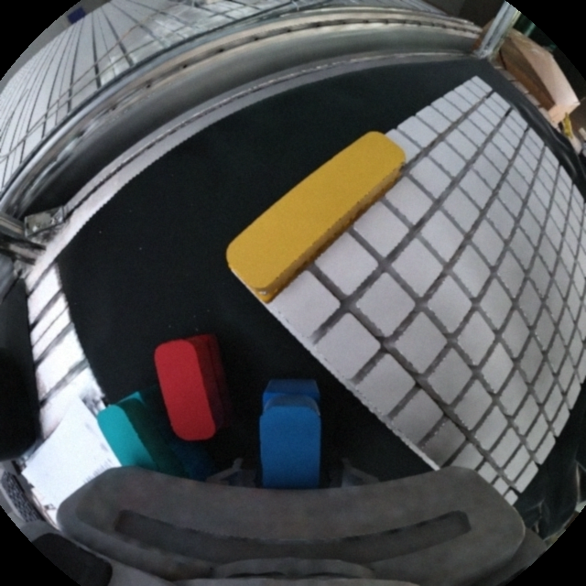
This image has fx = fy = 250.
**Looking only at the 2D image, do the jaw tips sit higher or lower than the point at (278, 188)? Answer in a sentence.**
The jaw tips are lower in the 2D image.

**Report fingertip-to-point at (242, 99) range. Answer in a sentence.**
Distance is 33.4 centimetres.

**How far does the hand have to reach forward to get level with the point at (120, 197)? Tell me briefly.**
Estimated 1.4 centimetres.

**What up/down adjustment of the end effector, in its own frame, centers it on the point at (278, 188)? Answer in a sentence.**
Shift 20.8 centimetres up to line up.

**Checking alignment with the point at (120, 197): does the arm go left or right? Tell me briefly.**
The point at (120, 197)? left.

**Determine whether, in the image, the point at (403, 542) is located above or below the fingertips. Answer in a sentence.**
In the image, the point at (403, 542) is below the fingertips.

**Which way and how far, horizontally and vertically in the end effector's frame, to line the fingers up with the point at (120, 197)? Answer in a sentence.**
To center the point at (120, 197) on the tool axis, the gripper moves 16.5 centimetres to the left and 21.7 centimetres up.

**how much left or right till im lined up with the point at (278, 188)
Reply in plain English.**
1.1 centimetres to the left to line up with the point at (278, 188).

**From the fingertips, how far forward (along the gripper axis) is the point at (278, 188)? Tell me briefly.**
About 1.4 centimetres, forward only.

